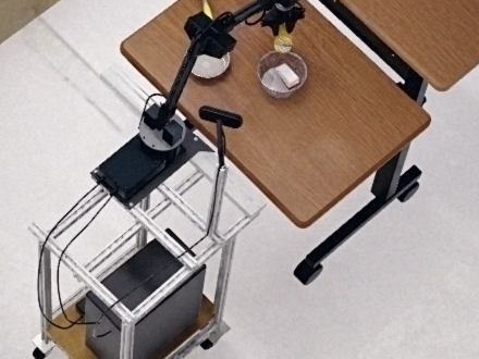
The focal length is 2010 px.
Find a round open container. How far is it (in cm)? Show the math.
Position in the image: (294, 62)
Edges: (263, 90), (298, 55)
Size in the image = sqrt((298 - 263)**2 + (90 - 55)**2) = 49 px
Physical size ~ 11.3 cm
Depth = focal length * physical size / size in the image = 2010 * 11.3 / 49 = 463.5 cm
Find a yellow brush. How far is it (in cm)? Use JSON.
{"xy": [281, 42], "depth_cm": 447.9}
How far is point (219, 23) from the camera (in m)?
4.182
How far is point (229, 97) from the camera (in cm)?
452.2
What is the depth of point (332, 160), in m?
4.473
